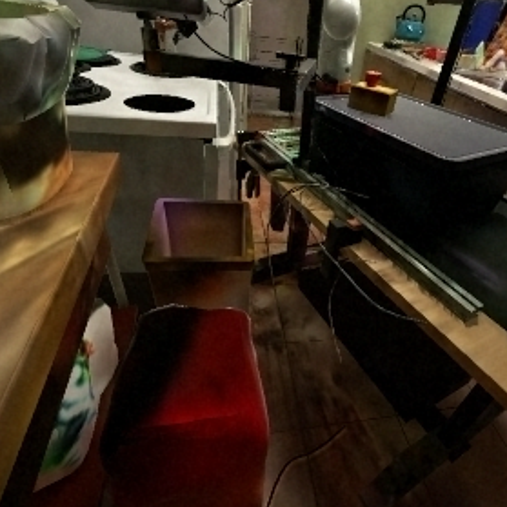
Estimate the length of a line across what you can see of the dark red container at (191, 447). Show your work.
True span ≈ 17.2 cm
Endpoints: (100, 442), (266, 452)
Apparent span = √((266 - 100)² + (452 - 442)²) = 166 px
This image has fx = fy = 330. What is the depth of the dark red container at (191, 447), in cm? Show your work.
Distance = focal length · true span / apparent span = 330 · 17.2 / 166 = 34.2 cm
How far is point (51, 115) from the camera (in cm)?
43.0
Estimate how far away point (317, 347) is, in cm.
138.0
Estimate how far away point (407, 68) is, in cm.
191.3
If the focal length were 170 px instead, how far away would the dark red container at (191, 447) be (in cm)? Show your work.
Distance = focal length · true span / apparent span = 170 · 17.2 / 166 = 17.6 cm
